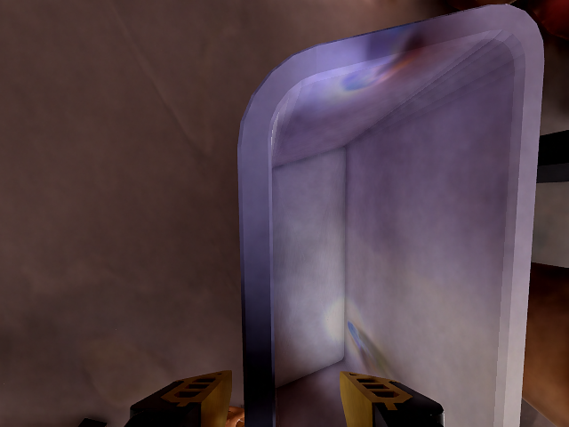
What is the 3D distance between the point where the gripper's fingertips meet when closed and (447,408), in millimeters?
146

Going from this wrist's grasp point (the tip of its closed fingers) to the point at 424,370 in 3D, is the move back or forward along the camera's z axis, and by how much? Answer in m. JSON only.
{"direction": "forward", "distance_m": 0.059}

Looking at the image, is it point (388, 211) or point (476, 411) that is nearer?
point (476, 411)

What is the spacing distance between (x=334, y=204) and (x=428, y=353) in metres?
0.200

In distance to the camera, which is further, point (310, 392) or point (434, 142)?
point (310, 392)

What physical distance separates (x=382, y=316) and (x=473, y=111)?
8.51 inches

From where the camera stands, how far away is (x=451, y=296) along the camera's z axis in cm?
17.5

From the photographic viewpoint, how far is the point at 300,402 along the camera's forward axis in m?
0.307

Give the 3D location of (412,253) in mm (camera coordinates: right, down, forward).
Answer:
(122, 38, 211)

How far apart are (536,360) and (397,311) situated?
21.7 cm

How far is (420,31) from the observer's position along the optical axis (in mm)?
117

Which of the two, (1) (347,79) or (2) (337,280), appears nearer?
(1) (347,79)

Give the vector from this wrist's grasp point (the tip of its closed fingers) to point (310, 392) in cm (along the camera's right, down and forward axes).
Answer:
(3.7, 14.7, 17.4)

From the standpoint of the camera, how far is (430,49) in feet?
0.397

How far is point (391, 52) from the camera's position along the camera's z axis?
11.6 centimetres

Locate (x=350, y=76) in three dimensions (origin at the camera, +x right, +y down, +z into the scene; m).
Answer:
(0.036, -0.075, 0.121)

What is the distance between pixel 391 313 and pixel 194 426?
8.68 inches

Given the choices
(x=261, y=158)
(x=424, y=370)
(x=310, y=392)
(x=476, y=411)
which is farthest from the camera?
(x=310, y=392)

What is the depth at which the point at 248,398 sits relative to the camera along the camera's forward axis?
4.59 inches

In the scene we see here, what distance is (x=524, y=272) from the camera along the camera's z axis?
0.454 feet

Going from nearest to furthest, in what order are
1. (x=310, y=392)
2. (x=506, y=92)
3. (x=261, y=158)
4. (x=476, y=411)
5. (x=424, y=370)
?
(x=261, y=158) < (x=506, y=92) < (x=476, y=411) < (x=424, y=370) < (x=310, y=392)

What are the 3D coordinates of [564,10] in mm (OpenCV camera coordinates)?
(404, -293, 320)

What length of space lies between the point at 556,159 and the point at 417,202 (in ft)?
0.606

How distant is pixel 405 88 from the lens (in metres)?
0.168

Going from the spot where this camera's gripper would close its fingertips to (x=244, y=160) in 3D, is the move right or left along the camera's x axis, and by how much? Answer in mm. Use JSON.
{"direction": "left", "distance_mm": 20}

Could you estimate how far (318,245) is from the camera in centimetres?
33.3

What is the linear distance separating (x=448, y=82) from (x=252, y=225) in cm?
18.2
